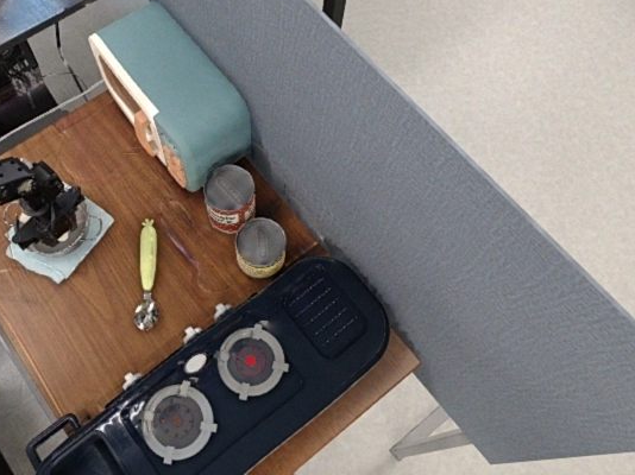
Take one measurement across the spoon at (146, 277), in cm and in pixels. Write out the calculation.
Physical size ≈ 15.3 cm
Opposite edges: (146, 218), (146, 329)
Size in the image = 329 − 218 = 111 px
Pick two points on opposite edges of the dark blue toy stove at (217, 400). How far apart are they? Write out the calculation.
Physical size ≈ 16.3 cm
Opposite edges: (179, 347), (261, 461)
Size in the image = √((261 − 179)² + (461 − 347)²) = 140 px
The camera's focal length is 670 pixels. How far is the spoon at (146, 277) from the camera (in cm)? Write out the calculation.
Distance from the camera = focal length × physical size / size in the image = 670 × 15.3 / 111 = 92.4 cm
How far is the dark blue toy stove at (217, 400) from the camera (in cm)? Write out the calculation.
Distance from the camera = focal length × physical size / size in the image = 670 × 16.3 / 140 = 78.0 cm
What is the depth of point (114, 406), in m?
0.788
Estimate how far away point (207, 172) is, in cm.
89.6
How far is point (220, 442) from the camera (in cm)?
77.4
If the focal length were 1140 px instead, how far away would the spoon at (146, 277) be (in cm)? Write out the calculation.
Distance from the camera = focal length × physical size / size in the image = 1140 × 15.3 / 111 = 157.1 cm
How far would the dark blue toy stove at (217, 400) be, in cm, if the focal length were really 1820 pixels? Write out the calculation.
Distance from the camera = focal length × physical size / size in the image = 1820 × 16.3 / 140 = 211.9 cm
